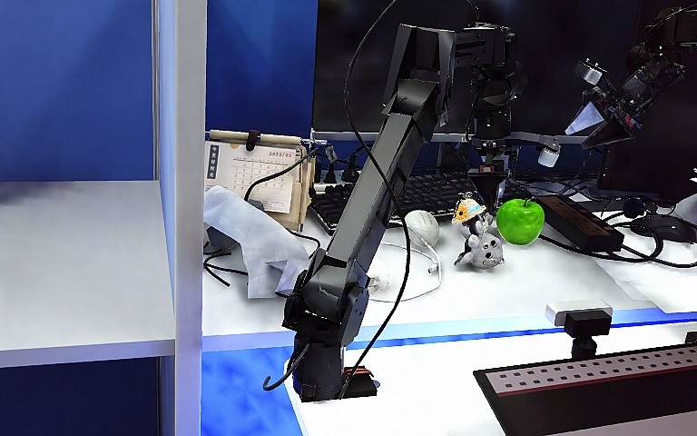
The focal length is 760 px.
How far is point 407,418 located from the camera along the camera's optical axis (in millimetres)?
854

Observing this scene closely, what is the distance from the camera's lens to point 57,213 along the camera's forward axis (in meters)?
1.314

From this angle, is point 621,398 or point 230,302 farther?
point 230,302

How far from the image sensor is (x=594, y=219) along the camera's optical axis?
1403 mm

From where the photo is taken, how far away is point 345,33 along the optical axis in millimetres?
1340

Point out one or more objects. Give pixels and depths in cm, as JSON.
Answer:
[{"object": "white crumpled sheet", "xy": [250, 229], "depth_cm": 117.9}, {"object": "green apple", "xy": [513, 221], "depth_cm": 132.5}, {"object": "black cable", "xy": [565, 247], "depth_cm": 134.2}]

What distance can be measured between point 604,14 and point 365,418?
0.967 m

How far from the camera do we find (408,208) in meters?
1.372

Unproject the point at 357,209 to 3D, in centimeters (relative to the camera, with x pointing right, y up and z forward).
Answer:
(1.0, 1.0, 88.3)

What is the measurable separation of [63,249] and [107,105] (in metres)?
0.355

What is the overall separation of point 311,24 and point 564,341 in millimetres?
778

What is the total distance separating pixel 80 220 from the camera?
4.255 ft

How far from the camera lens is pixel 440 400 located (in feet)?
2.933

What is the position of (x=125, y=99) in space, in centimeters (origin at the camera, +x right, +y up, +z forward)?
(-41.9, 22.3, 143.5)

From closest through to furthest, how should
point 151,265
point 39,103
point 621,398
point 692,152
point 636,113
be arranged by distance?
point 621,398 < point 151,265 < point 636,113 < point 39,103 < point 692,152

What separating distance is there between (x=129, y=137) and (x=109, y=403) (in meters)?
0.609

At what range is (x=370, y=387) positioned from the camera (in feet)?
2.927

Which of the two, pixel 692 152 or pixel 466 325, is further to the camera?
pixel 692 152
